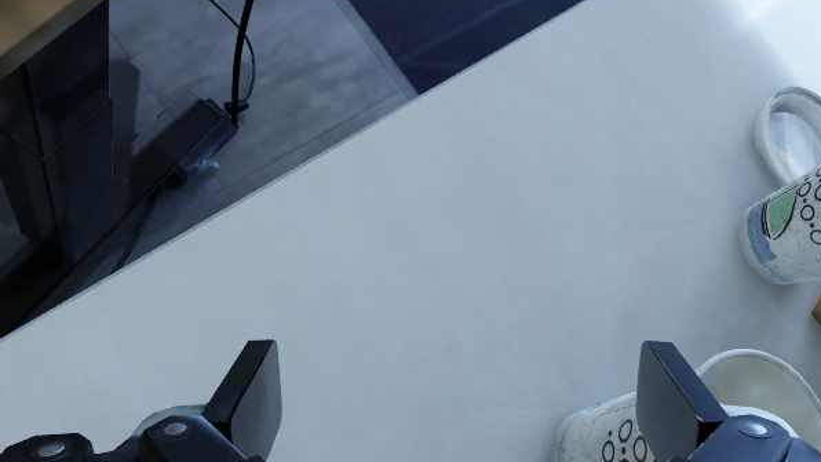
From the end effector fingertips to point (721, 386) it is 195mm.
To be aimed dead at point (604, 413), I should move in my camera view down.
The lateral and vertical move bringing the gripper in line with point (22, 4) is 257mm to the left and 100mm up.
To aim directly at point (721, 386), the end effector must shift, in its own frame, down.
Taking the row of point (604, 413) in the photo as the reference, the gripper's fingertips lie above it.
